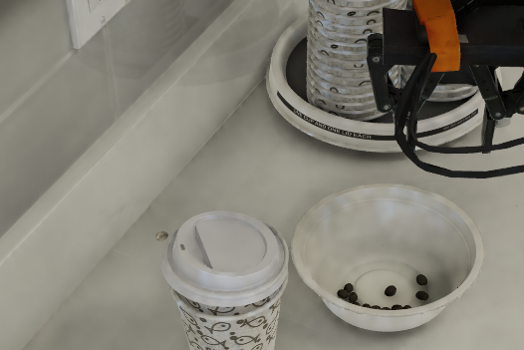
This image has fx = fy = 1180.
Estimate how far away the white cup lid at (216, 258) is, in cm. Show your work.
Real span ≈ 8.8 cm
Edges: (161, 258), (283, 258)
Span in the image = 283 - 161 = 122 px
Depth = focal length × real span / span in the image = 1180 × 8.8 / 122 = 85.1 cm
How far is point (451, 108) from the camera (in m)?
1.136
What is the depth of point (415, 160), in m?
0.773
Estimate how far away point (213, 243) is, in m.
0.850
